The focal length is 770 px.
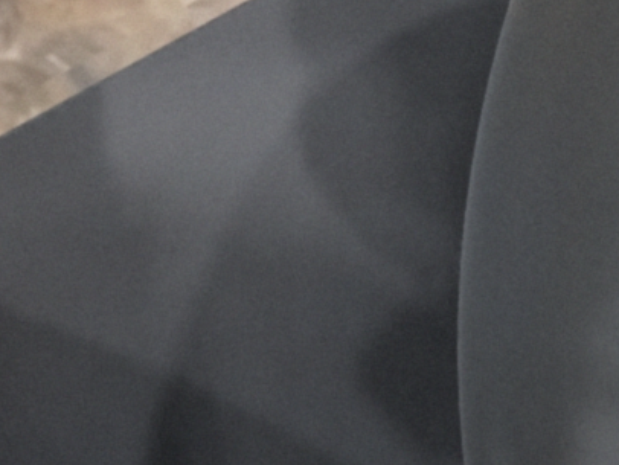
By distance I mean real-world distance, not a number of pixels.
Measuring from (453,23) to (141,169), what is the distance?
0.078 m

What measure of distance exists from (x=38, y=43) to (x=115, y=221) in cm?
124.1

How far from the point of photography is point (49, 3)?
129.1 centimetres

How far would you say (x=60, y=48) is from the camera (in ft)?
4.272

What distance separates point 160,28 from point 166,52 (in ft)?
4.009

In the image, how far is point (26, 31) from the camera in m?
1.290

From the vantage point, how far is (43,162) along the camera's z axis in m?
0.164

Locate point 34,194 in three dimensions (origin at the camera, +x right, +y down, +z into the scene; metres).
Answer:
(-0.057, -0.008, 0.165)

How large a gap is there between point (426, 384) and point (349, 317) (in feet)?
0.081

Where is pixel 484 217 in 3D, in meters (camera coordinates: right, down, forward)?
(0.028, -0.003, 0.122)

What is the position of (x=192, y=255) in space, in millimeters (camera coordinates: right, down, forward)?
(-25, 5, 172)

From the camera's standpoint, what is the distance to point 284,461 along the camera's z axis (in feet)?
0.591

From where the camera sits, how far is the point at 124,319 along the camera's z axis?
0.171 metres

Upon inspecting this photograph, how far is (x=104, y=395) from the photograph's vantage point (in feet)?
0.564

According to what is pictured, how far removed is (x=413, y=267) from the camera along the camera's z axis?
18.0cm

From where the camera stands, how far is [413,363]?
0.183 metres

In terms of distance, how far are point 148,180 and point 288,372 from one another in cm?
5.3
